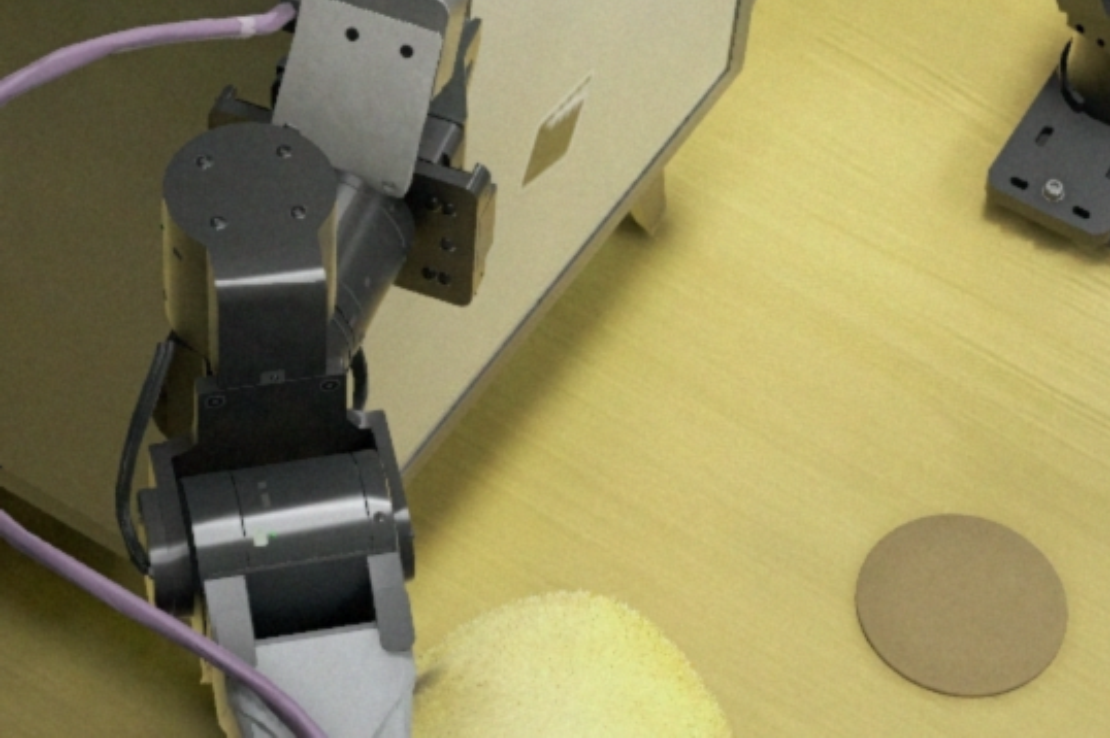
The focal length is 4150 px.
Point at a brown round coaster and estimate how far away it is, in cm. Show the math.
Location: (968, 588)
Edges: (860, 572), (1062, 639)
Size in pixels = √((1062 − 860)² + (639 − 572)²) = 213 px
Physical size ≈ 10.1 cm
Distance = focal length × physical size ÷ size in pixels = 4150 × 10.1 ÷ 213 = 196.8 cm
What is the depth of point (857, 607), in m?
1.969
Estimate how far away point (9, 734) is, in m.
1.889
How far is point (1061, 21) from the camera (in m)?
2.222
